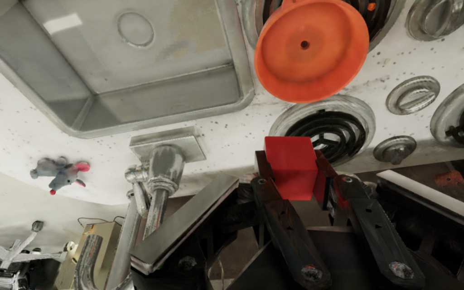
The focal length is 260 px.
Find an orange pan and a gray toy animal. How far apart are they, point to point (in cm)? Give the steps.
Orange pan: pixel (302, 34), depth: about 22.2 cm
Gray toy animal: pixel (60, 174), depth: about 37.0 cm
Gap in the image plane: about 33.2 cm
Depth gap = 37.0 - 22.2 = 14.8 cm
Distance = sqrt(gap in the image plane^2 + depth gap^2) = sqrt(33.2^2 + 14.8^2) = 36.3 cm
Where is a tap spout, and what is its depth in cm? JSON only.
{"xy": [86, 282], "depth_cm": 26.2}
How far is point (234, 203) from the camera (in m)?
0.12
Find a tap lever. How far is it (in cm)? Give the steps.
Location: (143, 197)
Opposite edges: (133, 164), (142, 217)
Span in the image = sqrt((142 - 133)^2 + (217 - 164)^2) = 54 px
Actual span: about 7.2 cm
Distance = focal length * actual span / span in the image = 260 * 7.2 / 54 = 34.7 cm
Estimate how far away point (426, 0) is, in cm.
21.6
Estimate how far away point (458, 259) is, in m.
0.10
